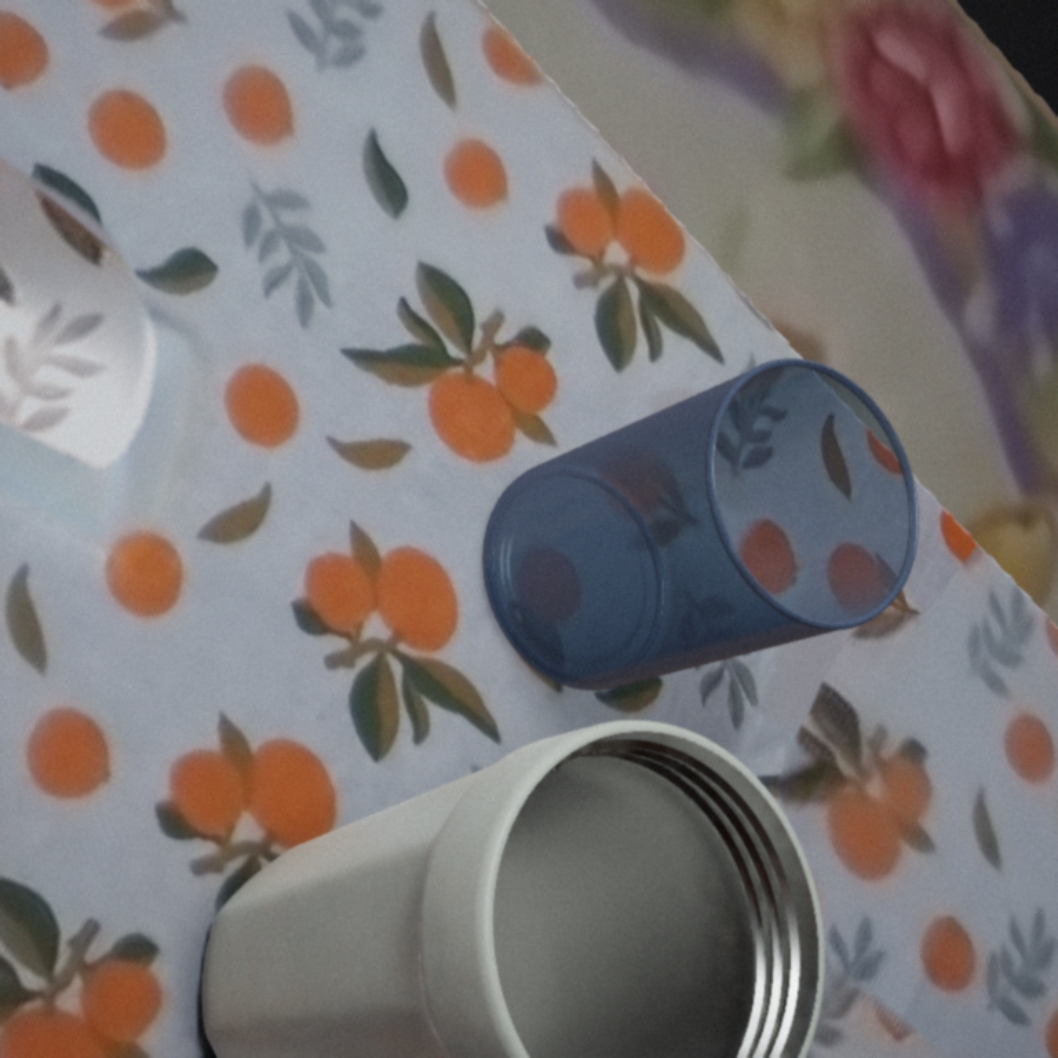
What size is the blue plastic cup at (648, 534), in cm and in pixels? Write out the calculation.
Real size ≈ 11.3 cm
Edge pixels: (483, 576), (910, 469)
Apparent size = √((910 - 483)² + (576 - 469)²) = 440 px
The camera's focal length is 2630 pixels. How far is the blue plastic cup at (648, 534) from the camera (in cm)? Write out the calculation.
Distance from the camera = focal length · real size / apparent size = 2630 · 11.3 / 440 = 67.5 cm
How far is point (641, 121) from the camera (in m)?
1.11
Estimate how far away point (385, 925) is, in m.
0.54
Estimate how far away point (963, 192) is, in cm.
122.1
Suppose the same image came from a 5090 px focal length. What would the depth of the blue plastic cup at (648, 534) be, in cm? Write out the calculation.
Distance from the camera = focal length · real size / apparent size = 5090 · 11.3 / 440 = 130.7 cm
